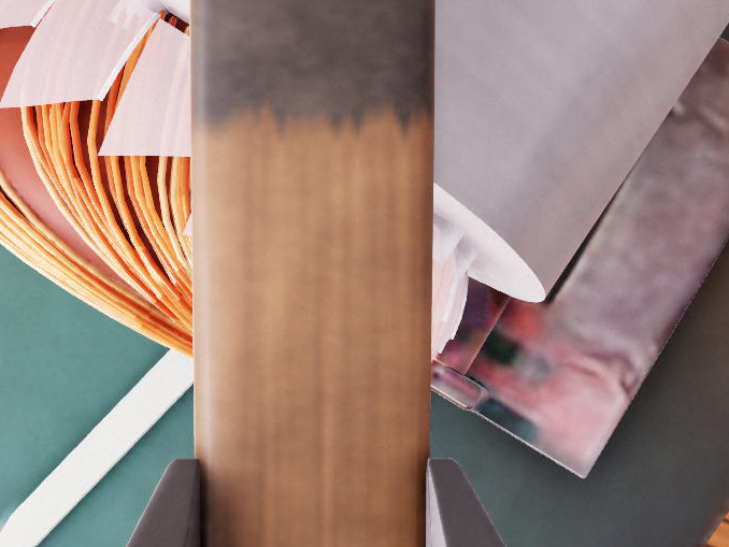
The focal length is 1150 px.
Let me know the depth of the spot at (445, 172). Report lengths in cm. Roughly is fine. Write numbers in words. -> Eighteen centimetres
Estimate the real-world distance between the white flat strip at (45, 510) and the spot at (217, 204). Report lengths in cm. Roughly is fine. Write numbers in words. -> Twenty-seven centimetres
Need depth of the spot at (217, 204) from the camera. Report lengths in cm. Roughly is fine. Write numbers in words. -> Twelve centimetres
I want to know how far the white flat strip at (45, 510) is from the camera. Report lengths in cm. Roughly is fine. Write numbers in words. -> Thirty-six centimetres
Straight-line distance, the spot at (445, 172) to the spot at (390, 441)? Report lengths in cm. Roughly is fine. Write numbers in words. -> Six centimetres
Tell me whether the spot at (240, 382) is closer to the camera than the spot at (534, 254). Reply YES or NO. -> YES
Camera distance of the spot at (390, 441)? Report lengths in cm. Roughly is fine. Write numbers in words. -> Thirteen centimetres
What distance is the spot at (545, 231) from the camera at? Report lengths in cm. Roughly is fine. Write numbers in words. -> Twenty centimetres
